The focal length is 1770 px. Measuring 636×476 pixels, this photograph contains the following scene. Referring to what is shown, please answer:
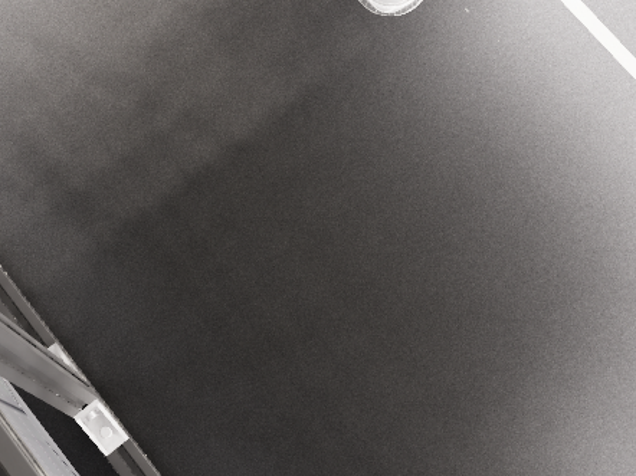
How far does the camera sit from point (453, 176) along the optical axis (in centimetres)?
115.8

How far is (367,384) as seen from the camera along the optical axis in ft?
3.72

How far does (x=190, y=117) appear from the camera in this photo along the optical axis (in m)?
1.17

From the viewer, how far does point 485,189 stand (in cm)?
115.7

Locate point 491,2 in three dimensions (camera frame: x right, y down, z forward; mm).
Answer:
(114, -156, 1179)

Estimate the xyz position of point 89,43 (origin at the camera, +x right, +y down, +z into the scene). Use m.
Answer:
(-0.152, -0.130, 1.174)

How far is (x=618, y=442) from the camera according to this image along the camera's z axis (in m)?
1.13

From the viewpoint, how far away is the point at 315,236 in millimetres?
1151

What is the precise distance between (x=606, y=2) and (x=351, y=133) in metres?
0.19

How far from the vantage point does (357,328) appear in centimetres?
114.1

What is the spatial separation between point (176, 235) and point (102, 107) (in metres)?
0.10

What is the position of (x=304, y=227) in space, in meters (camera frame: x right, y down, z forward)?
(-0.009, -0.007, 1.152)

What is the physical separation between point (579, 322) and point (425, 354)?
99 mm

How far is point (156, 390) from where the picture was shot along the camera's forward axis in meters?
1.13

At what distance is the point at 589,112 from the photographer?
3.824 feet

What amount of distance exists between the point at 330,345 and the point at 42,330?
18.3cm

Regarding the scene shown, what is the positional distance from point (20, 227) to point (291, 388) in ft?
0.67

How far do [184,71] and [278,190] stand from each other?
102 mm
